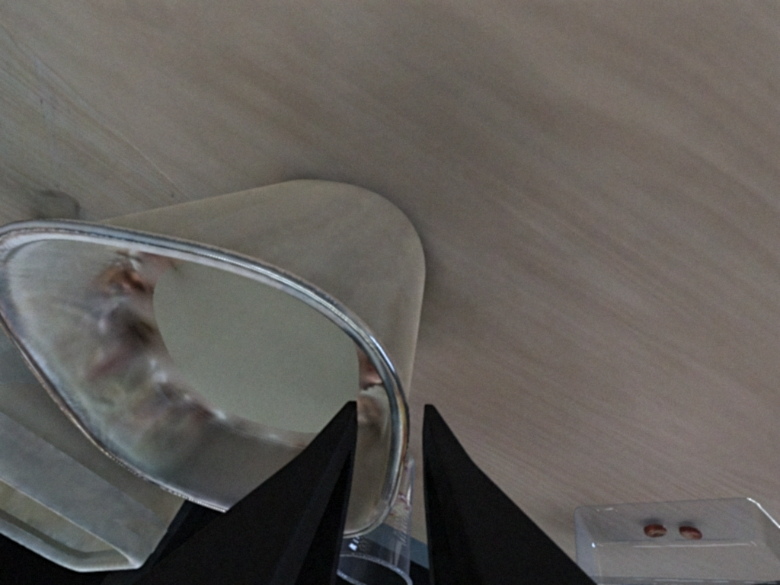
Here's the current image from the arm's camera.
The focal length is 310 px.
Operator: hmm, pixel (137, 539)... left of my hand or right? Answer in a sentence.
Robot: In this image, pixel (137, 539) sits on the gripper's left.
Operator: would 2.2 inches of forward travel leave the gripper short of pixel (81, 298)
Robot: no
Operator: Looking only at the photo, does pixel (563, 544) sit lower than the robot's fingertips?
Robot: Yes.
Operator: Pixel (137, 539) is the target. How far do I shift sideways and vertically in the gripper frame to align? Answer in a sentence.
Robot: The alignment correction needed for pixel (137, 539) in the gripper's own frame is 134 millimeters to the left and 105 millimeters down.
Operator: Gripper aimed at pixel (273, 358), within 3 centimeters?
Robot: no
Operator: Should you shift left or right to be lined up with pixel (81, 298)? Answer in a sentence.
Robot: From the hand's current position, pixel (81, 298) is to the left.
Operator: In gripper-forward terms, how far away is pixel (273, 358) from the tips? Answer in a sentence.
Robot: The remaining forward travel before the fingers are even with pixel (273, 358) is 34 millimeters.
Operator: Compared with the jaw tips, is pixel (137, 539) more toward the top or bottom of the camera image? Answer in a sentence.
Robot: Pixel (137, 539) is nearer the bottom of the camera image than the jaw tips.
